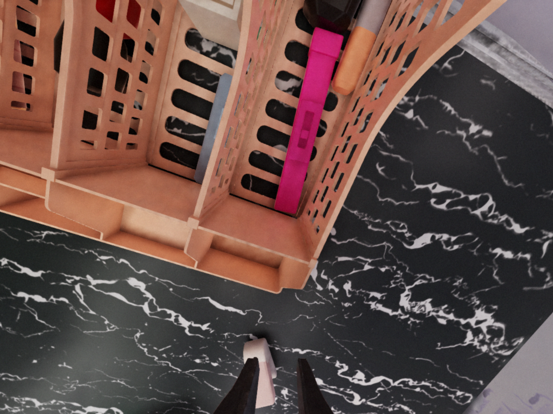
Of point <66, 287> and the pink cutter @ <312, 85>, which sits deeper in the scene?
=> Point <66, 287>.
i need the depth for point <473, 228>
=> About 220 mm.
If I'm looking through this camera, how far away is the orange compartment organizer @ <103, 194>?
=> About 123 mm.
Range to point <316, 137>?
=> About 192 mm.
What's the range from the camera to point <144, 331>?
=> About 259 mm.
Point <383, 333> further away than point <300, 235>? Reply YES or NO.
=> YES.
